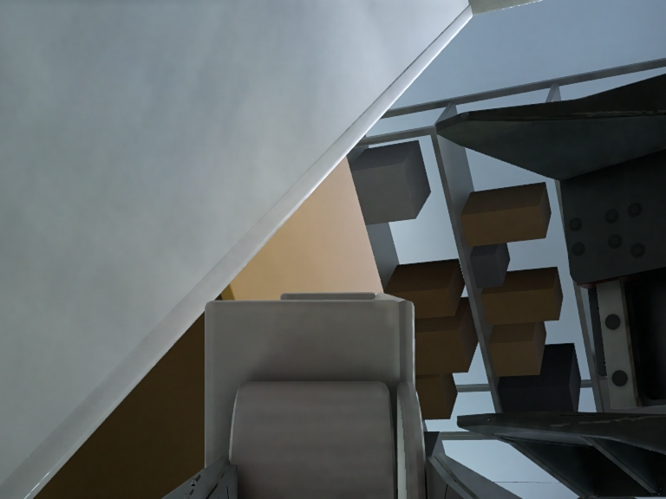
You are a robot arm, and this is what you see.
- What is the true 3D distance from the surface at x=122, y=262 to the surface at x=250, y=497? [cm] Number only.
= 18.7
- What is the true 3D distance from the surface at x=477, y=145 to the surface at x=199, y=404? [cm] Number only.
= 136.4
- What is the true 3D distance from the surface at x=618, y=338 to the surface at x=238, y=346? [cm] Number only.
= 21.0
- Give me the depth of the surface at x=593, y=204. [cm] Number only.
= 30.6
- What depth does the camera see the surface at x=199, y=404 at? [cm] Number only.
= 156.3
